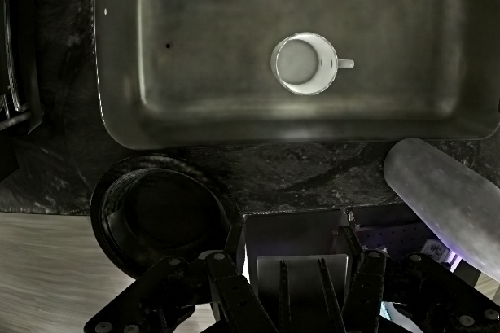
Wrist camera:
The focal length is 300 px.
Q: Tool frame: the white mug near (307,72)'s up/down offset from the tool axis? In inches, please. Positive means down.
A: -5.1
Q: Determine, in the wrist camera frame, whether the TCP must shift up or down to point straight at pixel (269,49).
A: up
Q: Need to align with pixel (37,49): what's my horizontal and vertical correction? In inches, please. Use signs: + is right and down.
A: (-11.3, -6.2)
Q: Which way is the white mug near (307,72) from the fingertips, left or right, and how far? In inches, please. Use signs: + is right.
A: 1.3
Q: How much space is there between your fingertips and pixel (164,233)? In inches, please.
A: 9.2
Q: What advance is still needed to bring the fingertips level with the white mug near (307,72)? In inches, please.
A: 11.2
Q: How far to go forward till I'm level with pixel (37,49)? In inches, please.
A: 4.1
